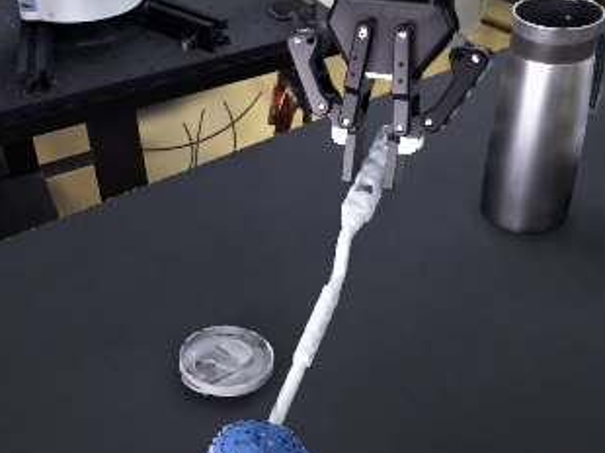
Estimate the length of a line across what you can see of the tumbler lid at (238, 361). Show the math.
Actual span ≈ 8.7 cm
Edges: (180, 361), (273, 361)
Span in pixels = 273 - 180 = 93 px
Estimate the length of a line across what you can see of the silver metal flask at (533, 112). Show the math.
Actual span ≈ 8.8 cm
Edges: (495, 105), (587, 122)
Span in pixels = sqrt((587 - 495)^2 + (122 - 105)^2) = 94 px
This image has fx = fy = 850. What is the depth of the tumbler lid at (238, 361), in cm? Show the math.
Depth = focal length * actual span / span in pixels = 850 * 8.7 / 93 = 79.5 cm
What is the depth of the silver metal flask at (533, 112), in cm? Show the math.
Depth = focal length * actual span / span in pixels = 850 * 8.8 / 94 = 79.6 cm
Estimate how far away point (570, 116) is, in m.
0.821
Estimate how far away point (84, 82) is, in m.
1.044
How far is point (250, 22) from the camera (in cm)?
116.5
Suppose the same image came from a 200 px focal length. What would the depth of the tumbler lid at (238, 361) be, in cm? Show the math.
Depth = focal length * actual span / span in pixels = 200 * 8.7 / 93 = 18.7 cm
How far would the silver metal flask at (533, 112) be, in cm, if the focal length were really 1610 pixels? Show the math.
Depth = focal length * actual span / span in pixels = 1610 * 8.8 / 94 = 150.7 cm
